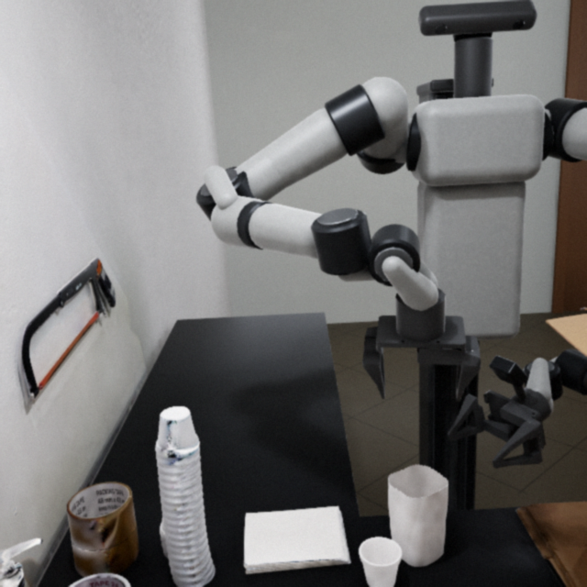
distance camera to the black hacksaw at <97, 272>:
120.2 cm.
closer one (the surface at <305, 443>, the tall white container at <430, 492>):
The tall white container at <430, 492>.
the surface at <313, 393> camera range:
129.6 cm.
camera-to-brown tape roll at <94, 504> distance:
83.3 cm.
